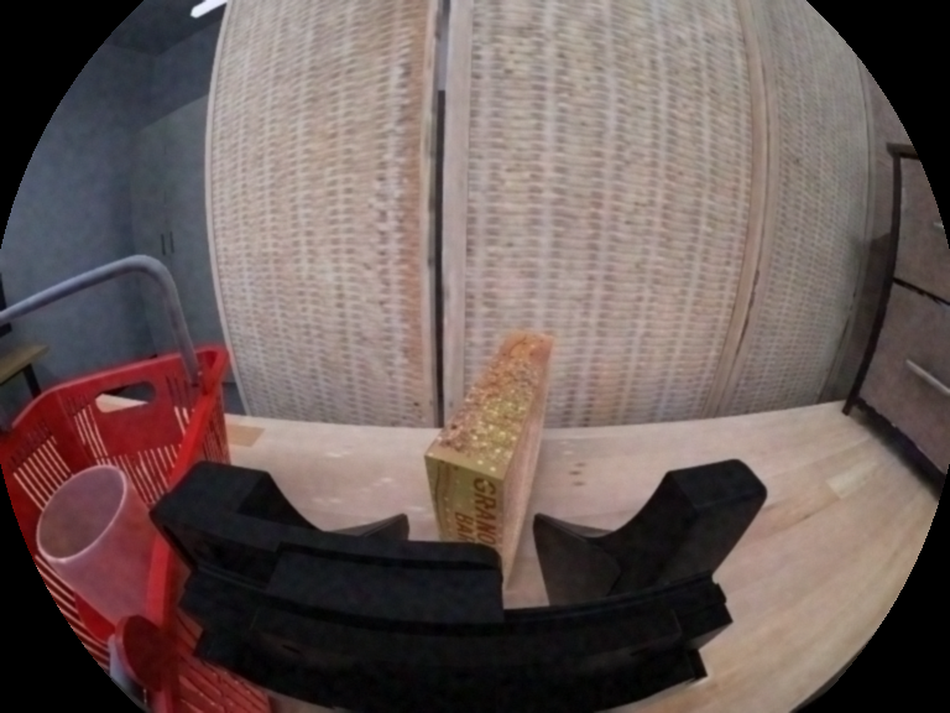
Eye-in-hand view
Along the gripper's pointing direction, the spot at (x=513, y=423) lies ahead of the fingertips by 2.4 centimeters.
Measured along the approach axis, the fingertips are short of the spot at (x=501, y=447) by 0.7 centimeters.
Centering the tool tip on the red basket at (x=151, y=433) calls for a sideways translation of 23.7 centimeters to the left.
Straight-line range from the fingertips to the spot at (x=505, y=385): 7.7 centimeters.
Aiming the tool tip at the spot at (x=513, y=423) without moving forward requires 2.0 centimeters to the right and 4.2 centimeters up.
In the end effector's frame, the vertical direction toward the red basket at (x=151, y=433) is up.
